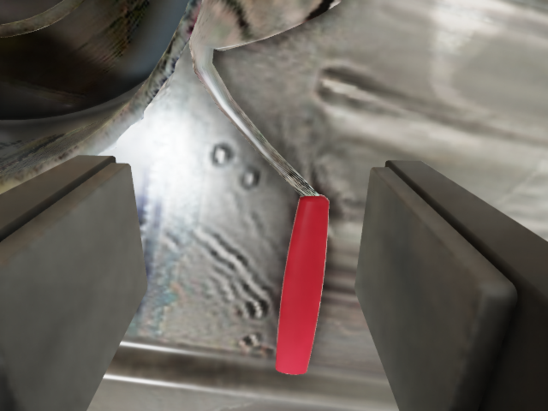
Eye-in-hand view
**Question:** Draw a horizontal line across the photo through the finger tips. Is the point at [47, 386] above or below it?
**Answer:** below

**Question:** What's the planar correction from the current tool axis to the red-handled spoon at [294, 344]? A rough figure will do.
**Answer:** 1 cm right, 6 cm down

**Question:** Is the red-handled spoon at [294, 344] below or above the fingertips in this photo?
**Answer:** below

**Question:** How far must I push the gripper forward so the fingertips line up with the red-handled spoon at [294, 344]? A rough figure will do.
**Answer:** 3 cm

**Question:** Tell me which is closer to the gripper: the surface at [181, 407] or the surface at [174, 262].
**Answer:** the surface at [174, 262]

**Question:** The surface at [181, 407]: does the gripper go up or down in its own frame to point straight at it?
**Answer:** down

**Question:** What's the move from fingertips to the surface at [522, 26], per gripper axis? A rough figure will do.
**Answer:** 7 cm right, 4 cm up, 4 cm forward

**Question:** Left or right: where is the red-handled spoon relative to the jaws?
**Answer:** right

